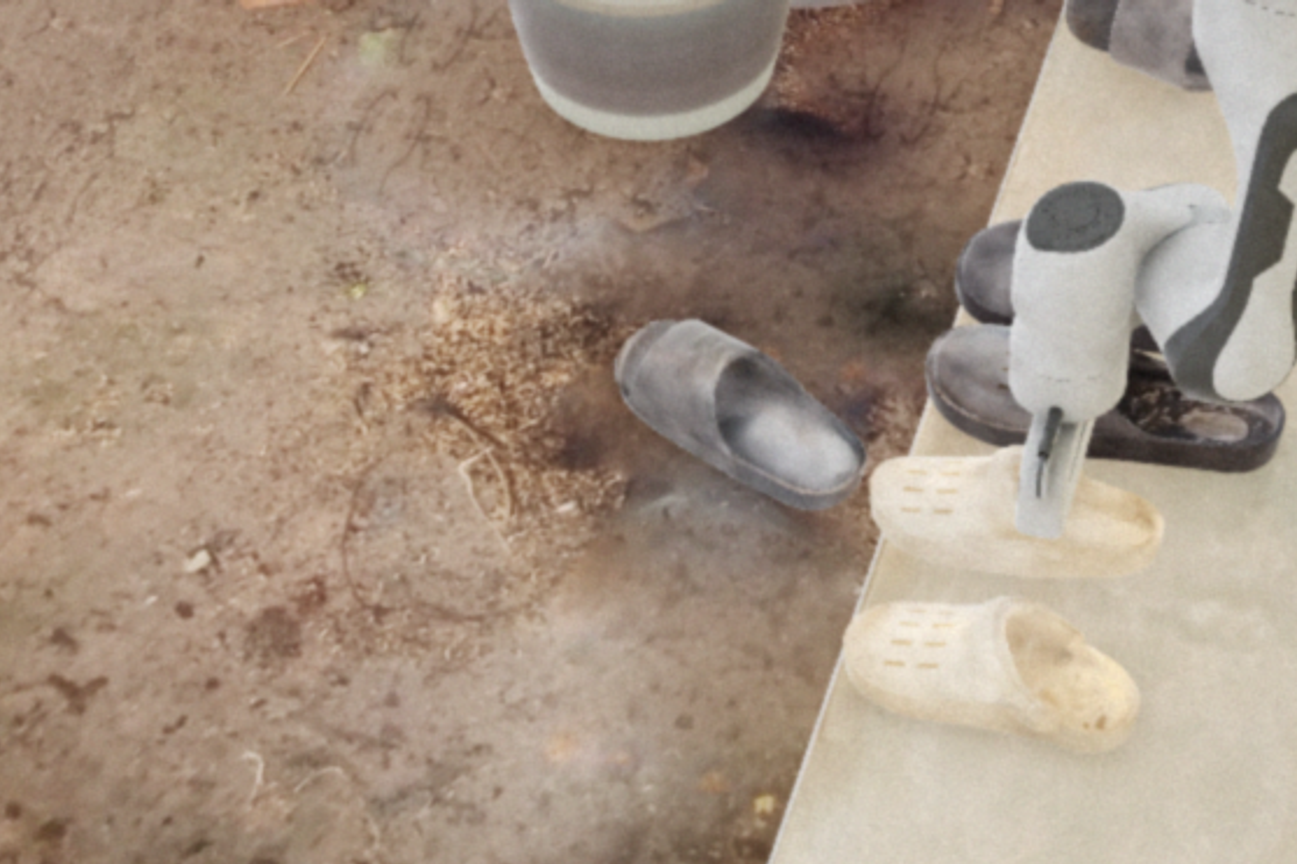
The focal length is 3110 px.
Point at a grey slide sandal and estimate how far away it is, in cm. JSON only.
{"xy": [709, 383], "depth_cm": 271.9}
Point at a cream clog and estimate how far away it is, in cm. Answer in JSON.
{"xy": [930, 660], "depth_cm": 237.3}
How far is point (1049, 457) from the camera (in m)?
2.31
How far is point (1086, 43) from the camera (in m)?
2.86
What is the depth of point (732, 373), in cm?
280.8
